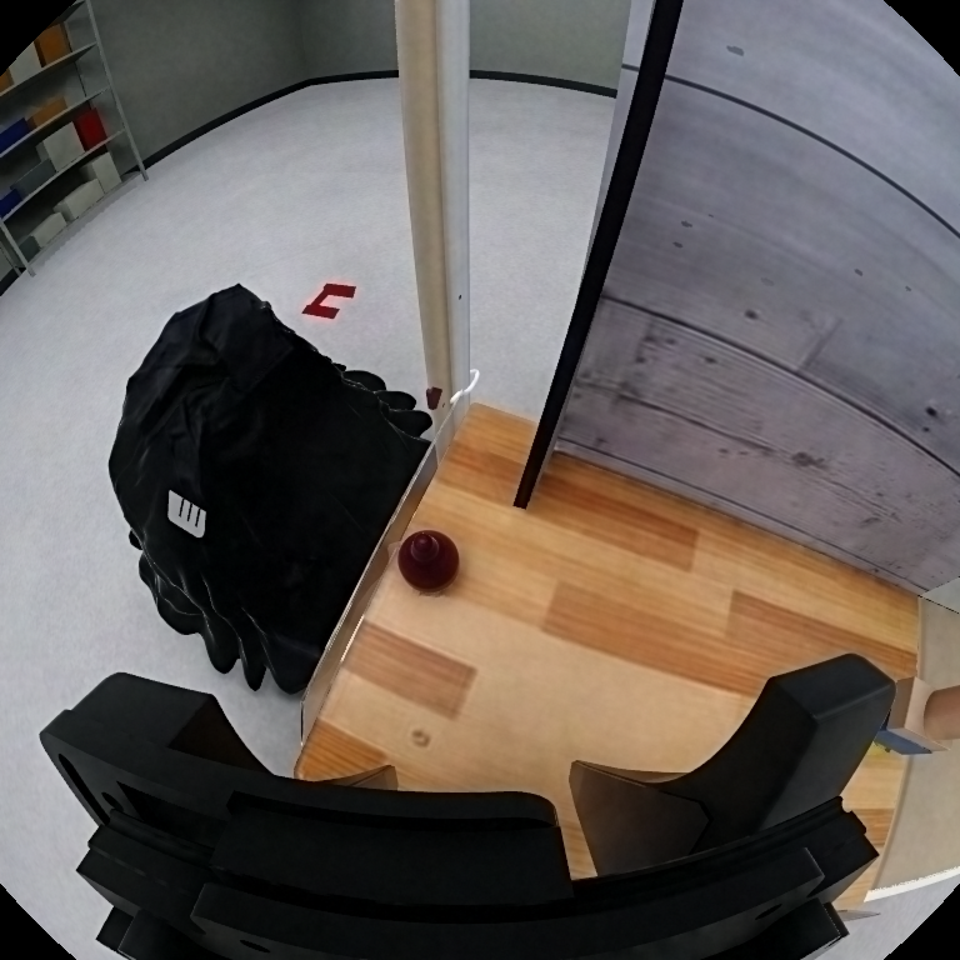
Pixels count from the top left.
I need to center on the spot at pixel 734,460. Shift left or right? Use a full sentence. The side of the gripper that the spot at pixel 734,460 is on is the right.
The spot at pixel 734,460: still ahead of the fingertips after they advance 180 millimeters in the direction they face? nope
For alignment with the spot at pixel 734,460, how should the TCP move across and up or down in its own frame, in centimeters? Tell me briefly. It's 13.3 centimeters right and 9.8 centimeters up.
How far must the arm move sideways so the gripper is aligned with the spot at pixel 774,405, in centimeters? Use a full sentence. Seen from the wrist camera, the spot at pixel 774,405 is offset from the fingertips by 13.0 centimeters right.
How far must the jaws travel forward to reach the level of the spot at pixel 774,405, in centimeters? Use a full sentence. Along where the gripper points, the separation between its tips and the spot at pixel 774,405 is 5.4 centimeters.
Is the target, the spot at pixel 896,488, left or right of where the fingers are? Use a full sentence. Compared with the jaws, the spot at pixel 896,488 is off to the right.
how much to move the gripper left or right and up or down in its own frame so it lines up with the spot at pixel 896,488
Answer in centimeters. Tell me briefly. You'd move 21.9 centimeters right and 9.3 centimeters up.
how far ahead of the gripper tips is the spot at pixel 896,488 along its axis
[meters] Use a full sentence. The spot at pixel 896,488 lies ahead of the gripper tips, along the gripper axis, by 0.038 meters.
